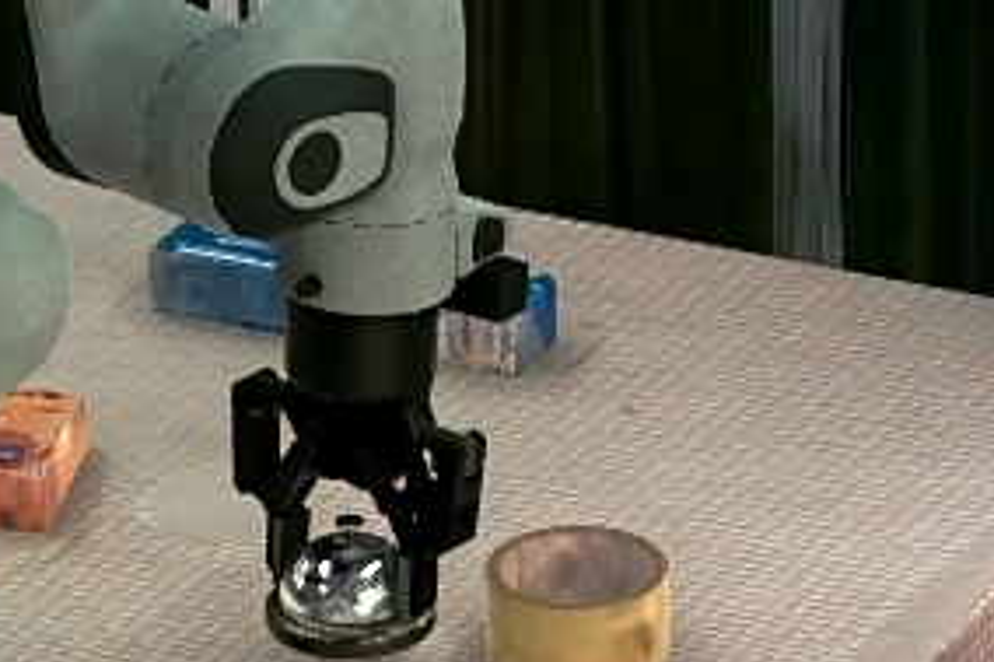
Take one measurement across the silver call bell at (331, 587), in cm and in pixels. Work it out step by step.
Real size ~ 7.0 cm
Opposite edges: (297, 553), (395, 651)
Size in pixels = sqrt((395 - 297)**2 + (651 - 553)**2) = 139 px
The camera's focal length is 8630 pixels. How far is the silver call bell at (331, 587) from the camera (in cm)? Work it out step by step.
Depth = focal length * real size / size in pixels = 8630 * 7.0 / 139 = 434.6 cm
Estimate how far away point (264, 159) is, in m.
4.063
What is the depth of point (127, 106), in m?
4.099
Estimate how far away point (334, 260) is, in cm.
416.2
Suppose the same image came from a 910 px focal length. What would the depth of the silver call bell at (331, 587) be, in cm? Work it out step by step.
Depth = focal length * real size / size in pixels = 910 * 7.0 / 139 = 45.8 cm
